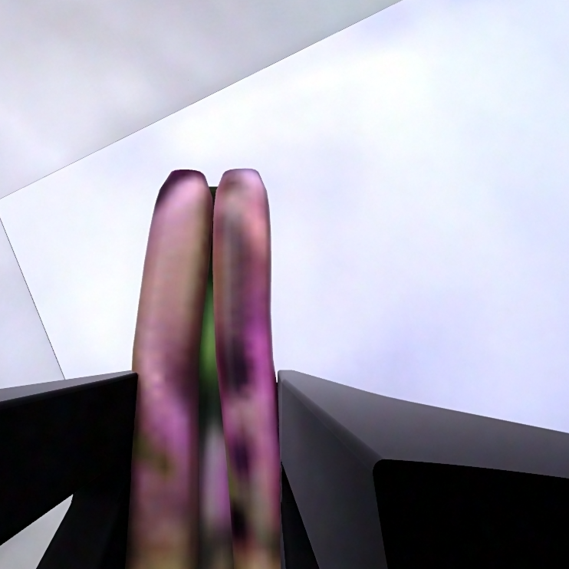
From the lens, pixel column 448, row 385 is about 0.12 meters away.
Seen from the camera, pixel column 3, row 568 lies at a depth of 0.11 meters.
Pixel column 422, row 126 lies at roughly 0.15 meters from the camera.
